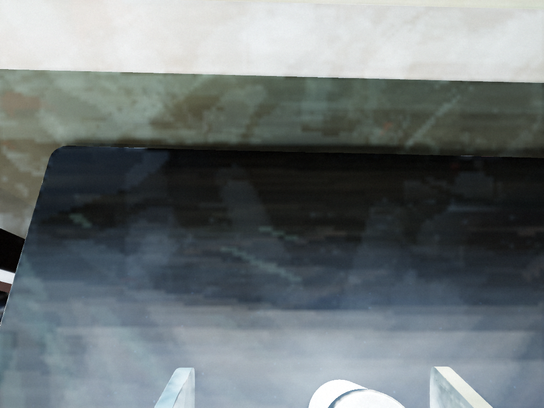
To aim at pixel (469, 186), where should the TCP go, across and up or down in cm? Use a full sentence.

Pointing the fingers straight at pixel (469, 186) calls for a shift of 14.3 centimeters to the right and 7.9 centimeters up.

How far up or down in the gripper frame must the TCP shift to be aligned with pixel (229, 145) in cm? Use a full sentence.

Looking through the wrist camera, the vertical separation between the gripper's forward line and pixel (229, 145) is 11.6 centimeters up.

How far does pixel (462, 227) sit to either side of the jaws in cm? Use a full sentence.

Seen from the wrist camera, pixel (462, 227) is offset from the fingertips by 13.1 centimeters to the right.

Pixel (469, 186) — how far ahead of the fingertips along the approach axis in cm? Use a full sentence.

In the pointing direction, the distance still to close between the jaws and pixel (469, 186) is 15.2 centimeters.

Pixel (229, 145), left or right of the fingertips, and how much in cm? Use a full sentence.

The left-right offset of pixel (229, 145) with respect to the end effector is 5.1 centimeters to the left.

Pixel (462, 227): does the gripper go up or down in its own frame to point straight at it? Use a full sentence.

For pointing at pixel (462, 227), the required vertical shift in gripper coordinates is up.

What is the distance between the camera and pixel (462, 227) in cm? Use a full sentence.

From the lens, pixel (462, 227) is about 28.9 centimeters away.

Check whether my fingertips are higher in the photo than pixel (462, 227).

No.

